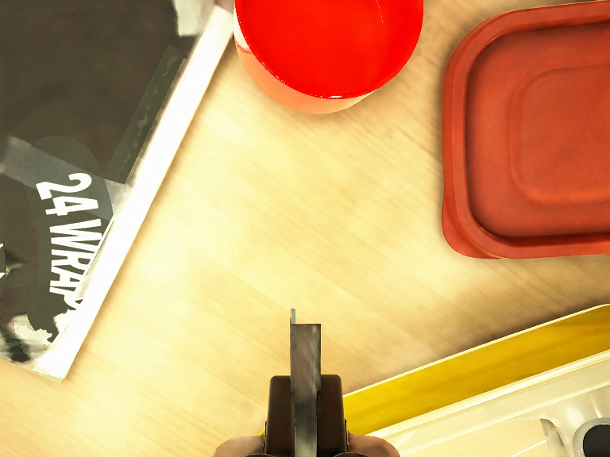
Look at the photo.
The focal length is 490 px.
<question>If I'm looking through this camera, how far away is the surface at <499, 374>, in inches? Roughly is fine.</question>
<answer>9 inches</answer>
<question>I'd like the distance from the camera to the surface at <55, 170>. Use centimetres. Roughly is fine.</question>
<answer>23 centimetres</answer>
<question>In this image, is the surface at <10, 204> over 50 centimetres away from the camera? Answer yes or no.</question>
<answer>No</answer>
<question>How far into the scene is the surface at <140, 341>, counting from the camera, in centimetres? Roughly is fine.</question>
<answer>26 centimetres</answer>
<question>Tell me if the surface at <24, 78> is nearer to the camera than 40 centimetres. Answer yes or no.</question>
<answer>Yes</answer>
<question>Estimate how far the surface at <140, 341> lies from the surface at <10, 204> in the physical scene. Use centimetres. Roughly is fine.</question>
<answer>9 centimetres</answer>
